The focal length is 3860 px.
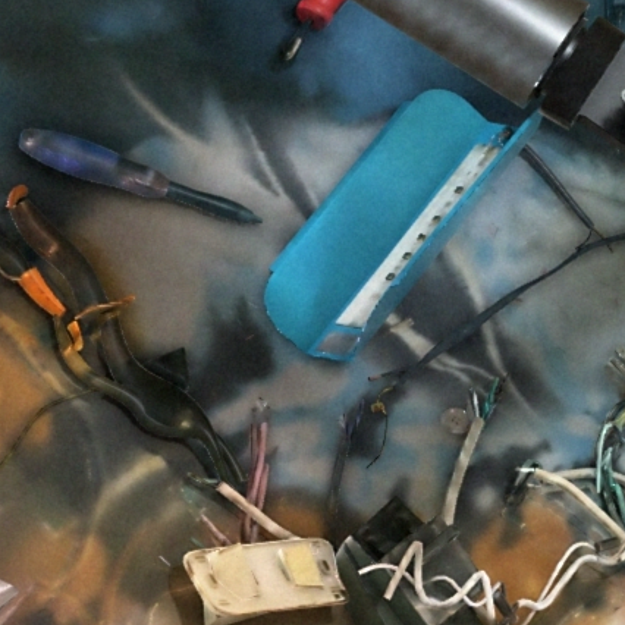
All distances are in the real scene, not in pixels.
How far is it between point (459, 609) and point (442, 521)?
0.06m

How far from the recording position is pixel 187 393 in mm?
2408

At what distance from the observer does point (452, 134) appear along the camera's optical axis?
2562 millimetres

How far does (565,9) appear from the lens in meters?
2.04

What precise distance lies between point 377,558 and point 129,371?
0.634 ft

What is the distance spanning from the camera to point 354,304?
8.129 feet

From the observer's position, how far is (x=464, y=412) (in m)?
2.48

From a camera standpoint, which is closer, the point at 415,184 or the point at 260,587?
the point at 260,587

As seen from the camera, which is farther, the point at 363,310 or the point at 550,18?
the point at 363,310

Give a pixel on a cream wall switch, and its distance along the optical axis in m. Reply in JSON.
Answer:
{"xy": [269, 572], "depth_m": 2.357}

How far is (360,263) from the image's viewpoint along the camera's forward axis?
8.197 ft

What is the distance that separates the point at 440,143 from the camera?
8.384 feet

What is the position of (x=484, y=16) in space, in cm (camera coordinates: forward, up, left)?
(203.2, 15.5, -9.1)

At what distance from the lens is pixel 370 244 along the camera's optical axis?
8.224ft

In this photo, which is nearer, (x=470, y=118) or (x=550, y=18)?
(x=550, y=18)

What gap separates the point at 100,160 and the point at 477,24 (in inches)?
18.57

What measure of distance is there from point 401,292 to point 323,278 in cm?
6.1

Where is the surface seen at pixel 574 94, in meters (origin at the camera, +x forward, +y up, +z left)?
(2.034, 0.115, -0.138)

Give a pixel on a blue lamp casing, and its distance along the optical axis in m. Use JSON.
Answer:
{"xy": [316, 311], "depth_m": 2.473}
